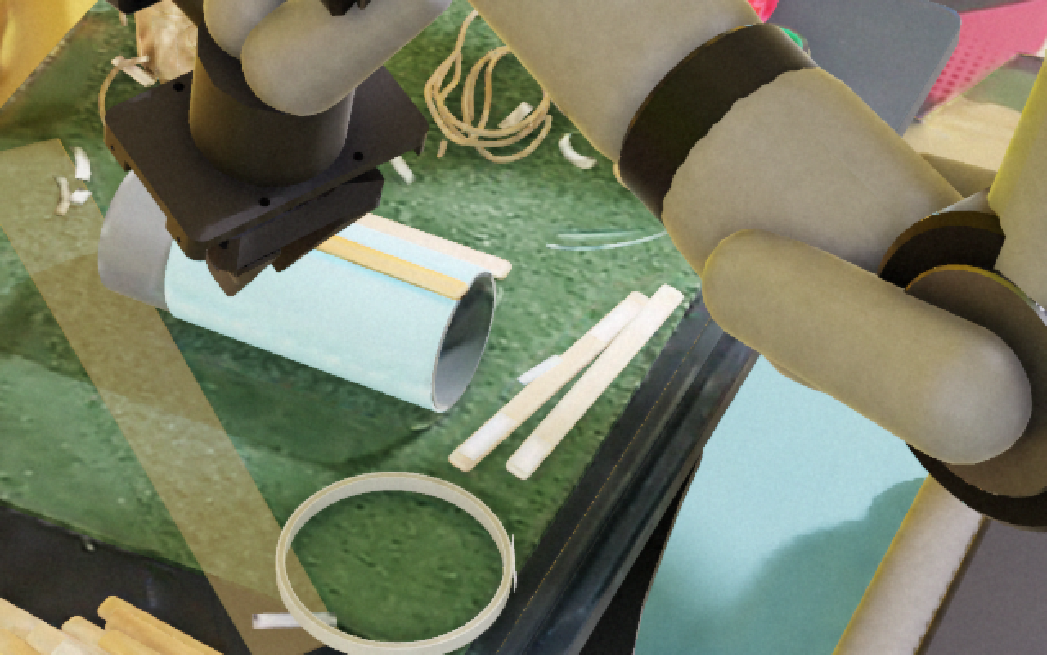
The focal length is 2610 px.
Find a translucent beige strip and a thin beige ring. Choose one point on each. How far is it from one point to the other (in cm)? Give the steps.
Translucent beige strip: at (157, 370), depth ~ 113.1 cm
Thin beige ring: at (310, 626), depth ~ 102.3 cm
Difference across the image ~ 12.4 cm
Depth difference = 113.1 - 102.3 = 10.8 cm
Straight-line distance = sqrt(difference across the image**2 + depth difference**2) = sqrt(12.4**2 + 10.8**2) = 16.4 cm
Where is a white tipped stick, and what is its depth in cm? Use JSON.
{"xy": [570, 411], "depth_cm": 111.7}
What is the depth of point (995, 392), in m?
0.641
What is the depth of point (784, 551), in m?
1.353
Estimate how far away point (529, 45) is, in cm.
76.3
